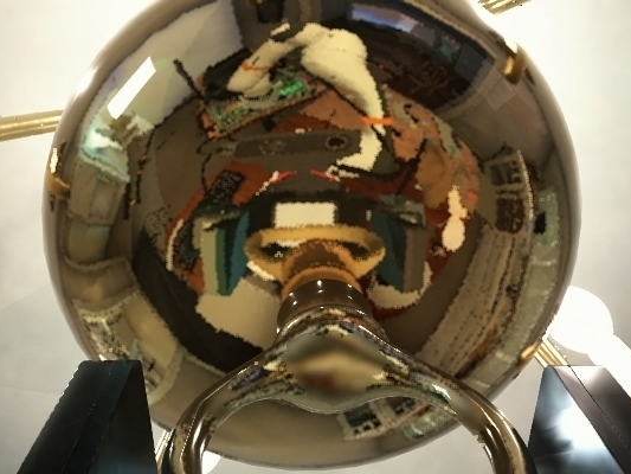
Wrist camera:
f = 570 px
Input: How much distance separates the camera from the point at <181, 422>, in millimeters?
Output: 67 mm
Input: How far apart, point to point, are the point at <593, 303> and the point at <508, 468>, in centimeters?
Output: 38.3 cm
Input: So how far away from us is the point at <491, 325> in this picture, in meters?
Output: 0.107 m
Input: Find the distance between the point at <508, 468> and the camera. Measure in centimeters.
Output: 6.1 cm
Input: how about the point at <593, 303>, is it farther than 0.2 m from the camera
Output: yes
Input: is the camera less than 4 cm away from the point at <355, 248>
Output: no
